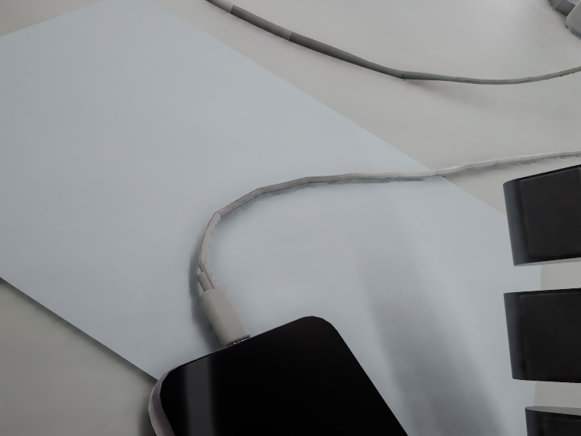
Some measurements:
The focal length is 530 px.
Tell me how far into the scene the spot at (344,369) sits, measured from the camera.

18.0 cm.

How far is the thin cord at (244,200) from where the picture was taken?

23.4 cm.

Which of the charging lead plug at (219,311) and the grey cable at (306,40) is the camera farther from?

The grey cable.

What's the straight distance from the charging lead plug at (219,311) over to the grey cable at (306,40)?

24.7 cm.

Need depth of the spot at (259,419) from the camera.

15.8 cm.

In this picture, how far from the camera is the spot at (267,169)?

26.4 cm.

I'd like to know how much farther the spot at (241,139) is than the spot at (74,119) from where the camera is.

3.6 cm.

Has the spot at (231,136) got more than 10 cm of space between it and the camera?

Yes.

